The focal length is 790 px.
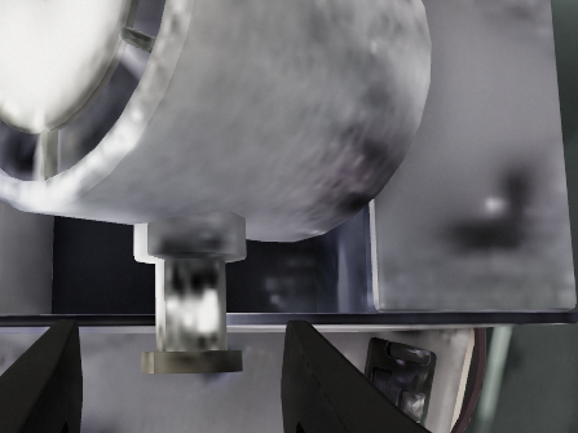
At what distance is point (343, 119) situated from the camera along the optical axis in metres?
0.111

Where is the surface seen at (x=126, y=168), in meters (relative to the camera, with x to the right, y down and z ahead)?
(-0.020, -0.006, 0.092)

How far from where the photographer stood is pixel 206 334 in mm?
111

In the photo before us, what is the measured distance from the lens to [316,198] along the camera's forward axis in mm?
120

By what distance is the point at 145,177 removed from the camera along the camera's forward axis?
0.095 m

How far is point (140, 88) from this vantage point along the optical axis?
8.8 cm

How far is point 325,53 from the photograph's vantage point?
0.104 m

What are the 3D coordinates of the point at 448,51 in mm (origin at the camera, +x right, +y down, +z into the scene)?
(26, -28, 135)

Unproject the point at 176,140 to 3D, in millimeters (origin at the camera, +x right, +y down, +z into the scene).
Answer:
(-14, -9, 93)

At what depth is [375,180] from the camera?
0.411 ft

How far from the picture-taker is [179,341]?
11.1 centimetres

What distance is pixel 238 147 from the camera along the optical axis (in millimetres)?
100
